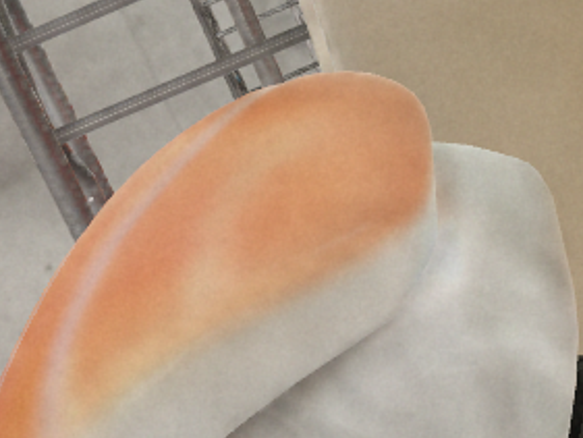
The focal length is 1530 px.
Roughly how far is the surface at (106,335) from the surface at (220,391) in the actual scene?
Answer:
0.6 centimetres
what is distance of the surface at (32,123) to the camera
Answer:
28.7 centimetres
Checking: how far is the surface at (258,283) from the surface at (376,366)?
Answer:
0.7 centimetres
